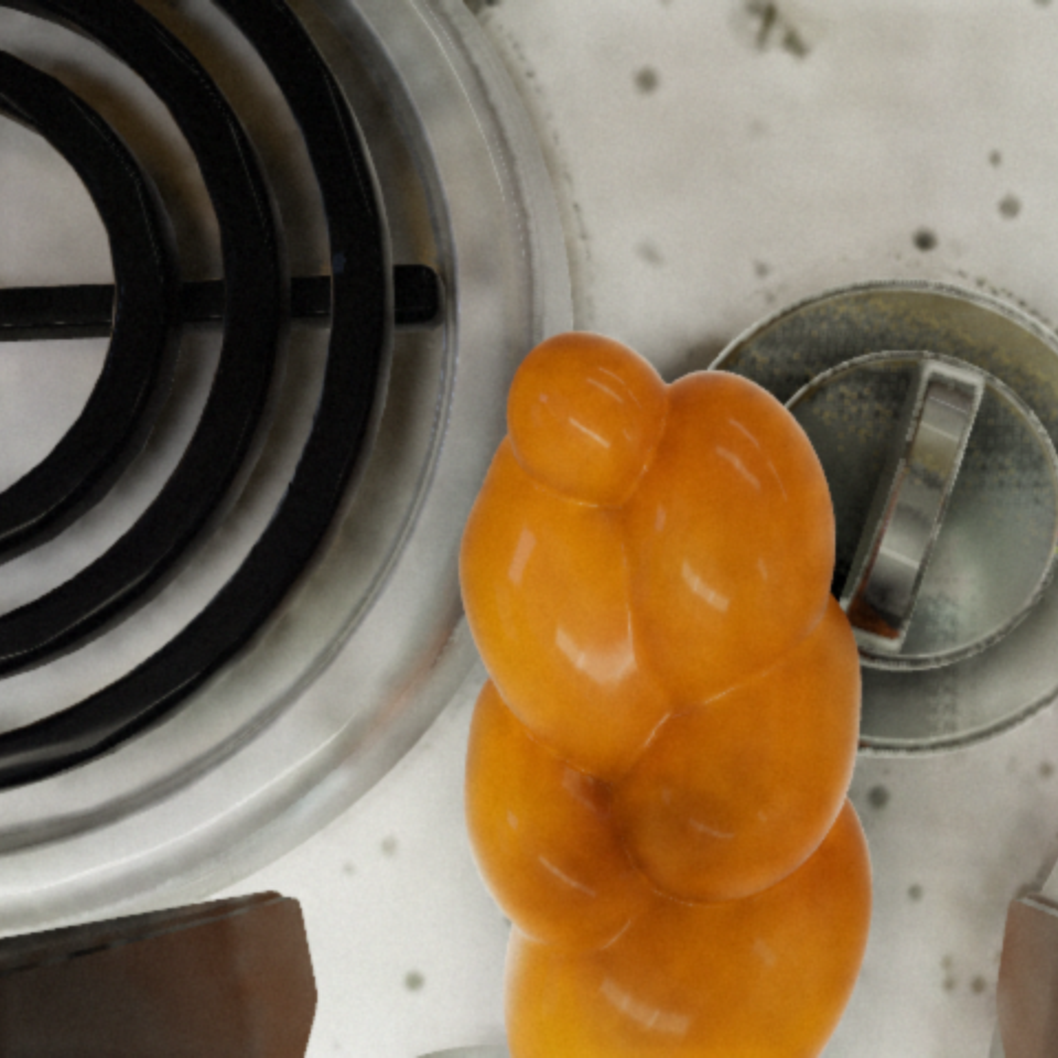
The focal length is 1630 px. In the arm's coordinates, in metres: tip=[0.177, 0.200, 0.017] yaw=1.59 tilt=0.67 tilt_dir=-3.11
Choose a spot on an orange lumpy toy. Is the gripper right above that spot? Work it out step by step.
Orange lumpy toy: pixel (611, 772)
Going straight down, the gripper lands at: (667, 888)
Gap right in the image ≈ -0.005 m
Gap up in the image ≈ 0.010 m
Image right, in the arm's axes = (cos(yaw), sin(yaw)) = (cos(1.59), sin(1.59)) = (-0.019, 1.000)
Image up, in the arm's axes = (-sin(yaw), cos(yaw)) = (-1.000, -0.019)
Move = gap right · image right + gap up · image up = -0.005 · (-0.019, 1.000) + 0.010 · (-1.000, -0.019) = (-0.010, -0.005) m
Goal = tip + move = (0.177, 0.200) + (-0.010, -0.005) = (0.167, 0.195) m
Distance to move = √((-0.010)² + (-0.005)²) = 0.011 m
Lined up (within 0.02 m)? 0.011 < 0.02, so yes
